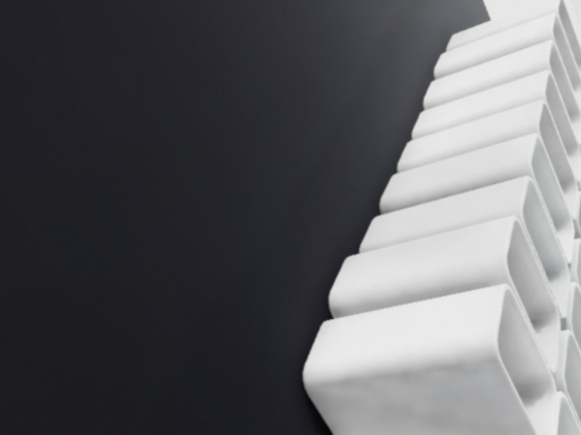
How much farther than the point at (171, 78) is the point at (452, 202) from the camera in centimetres? No need to be exact.
Answer: Compared with the point at (171, 78), the point at (452, 202) is farther from the lens by 5 centimetres.
Tell me: the point at (146, 138) or the point at (575, 205), which is nearer the camera?
Answer: Between the point at (146, 138) and the point at (575, 205), the one that comes first in depth is the point at (146, 138).
Judge whether the point at (206, 235) lies more than 9 centimetres away from the camera. Return a boolean.
Answer: True
i need the depth for the point at (94, 293)
Give it in centimetres. No need to be exact.
Answer: The depth at the point at (94, 293) is 15 centimetres.
How far back from the lens is the point at (12, 309) in centimetres? No need to be exact.
Answer: In camera coordinates, the point at (12, 309) has a depth of 13 centimetres.
Now find how far the point at (171, 78) is from the point at (206, 235). Give it in centimetres. No need to be exact.
Answer: Between the point at (206, 235) and the point at (171, 78), the distance is 4 centimetres.
